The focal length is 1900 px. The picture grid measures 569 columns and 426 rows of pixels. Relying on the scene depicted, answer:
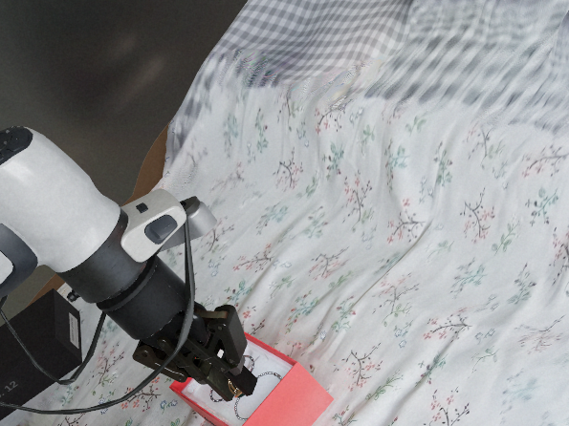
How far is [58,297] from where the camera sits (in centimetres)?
232.5

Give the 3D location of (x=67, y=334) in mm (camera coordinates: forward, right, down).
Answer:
(2286, -261, 147)

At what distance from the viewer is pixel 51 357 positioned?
2.267 metres

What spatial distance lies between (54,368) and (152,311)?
1.608ft

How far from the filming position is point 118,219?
1.789 meters

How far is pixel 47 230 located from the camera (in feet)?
5.760

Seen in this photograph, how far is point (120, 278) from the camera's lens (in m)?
1.787

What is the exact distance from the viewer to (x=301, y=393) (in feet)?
6.167

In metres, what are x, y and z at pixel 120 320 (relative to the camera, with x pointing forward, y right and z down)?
(1.829, -0.158, 0.104)

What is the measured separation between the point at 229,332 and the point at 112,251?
0.145 meters

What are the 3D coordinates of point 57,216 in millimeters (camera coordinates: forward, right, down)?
(1751, -209, 3)

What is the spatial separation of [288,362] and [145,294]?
0.594ft

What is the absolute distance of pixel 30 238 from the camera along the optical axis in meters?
1.766

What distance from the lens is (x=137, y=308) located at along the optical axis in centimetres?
181.4

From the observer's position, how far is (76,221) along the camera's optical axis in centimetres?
176.1
